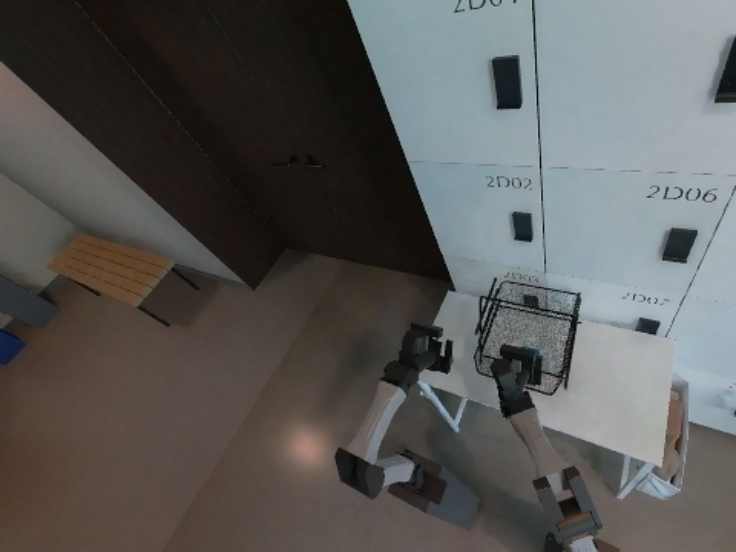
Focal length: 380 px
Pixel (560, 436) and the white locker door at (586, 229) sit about 4.0 feet from each other.
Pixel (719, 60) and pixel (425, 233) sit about 5.4 feet from each other.
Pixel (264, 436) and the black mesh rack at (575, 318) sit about 6.6 feet from each other.
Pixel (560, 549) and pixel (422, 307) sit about 5.3 feet from each other.
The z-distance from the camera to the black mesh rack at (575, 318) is 3.4 feet.
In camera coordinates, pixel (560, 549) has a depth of 3.1 feet.
